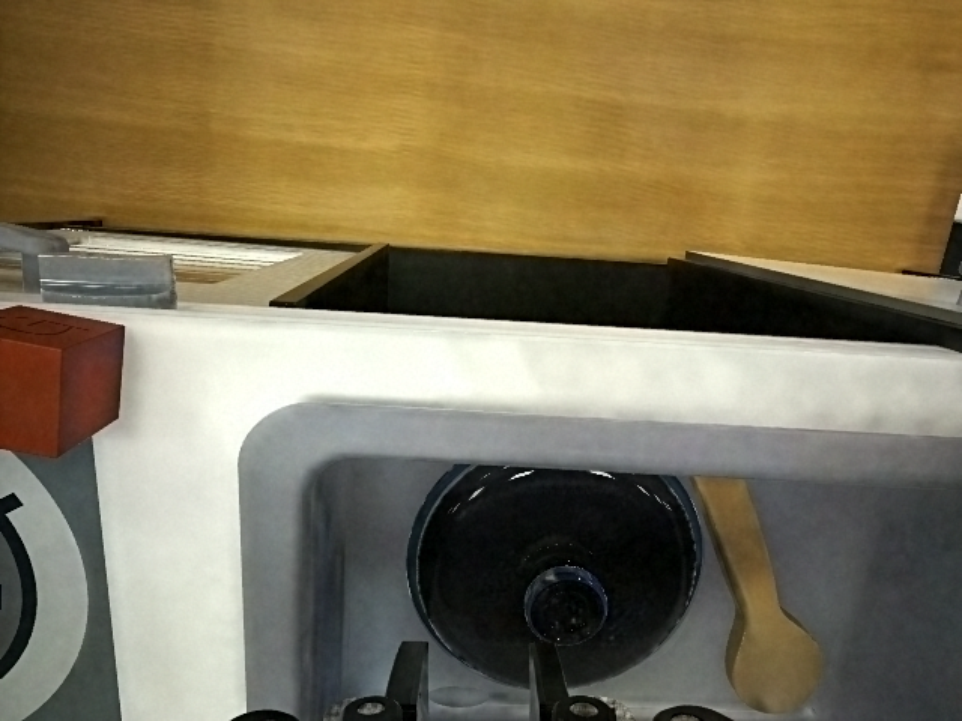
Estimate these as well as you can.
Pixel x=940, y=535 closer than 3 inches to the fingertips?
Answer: no
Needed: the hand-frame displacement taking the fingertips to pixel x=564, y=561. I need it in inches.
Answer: right: 1.3 / up: 0.6 / forward: 3.1
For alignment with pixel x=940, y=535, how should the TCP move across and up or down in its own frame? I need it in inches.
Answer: right: 6.6 / up: 1.0
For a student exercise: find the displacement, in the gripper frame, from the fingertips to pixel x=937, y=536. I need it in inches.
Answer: right: 6.6 / up: 1.0 / forward: 2.5
